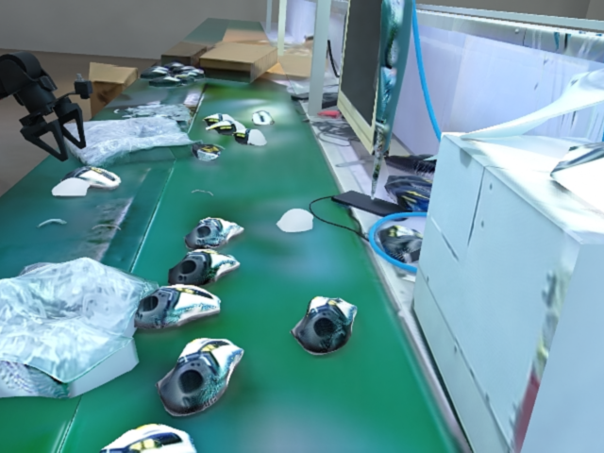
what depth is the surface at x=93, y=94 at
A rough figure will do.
233 centimeters
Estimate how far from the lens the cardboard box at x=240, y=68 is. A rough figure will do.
255 centimeters
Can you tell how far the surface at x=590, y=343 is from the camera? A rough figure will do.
40 centimeters
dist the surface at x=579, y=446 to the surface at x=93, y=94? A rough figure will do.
232 centimeters
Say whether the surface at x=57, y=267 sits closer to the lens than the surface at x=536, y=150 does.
no
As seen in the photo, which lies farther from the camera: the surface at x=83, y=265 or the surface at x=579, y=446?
the surface at x=83, y=265
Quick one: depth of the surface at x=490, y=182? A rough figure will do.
52 centimeters
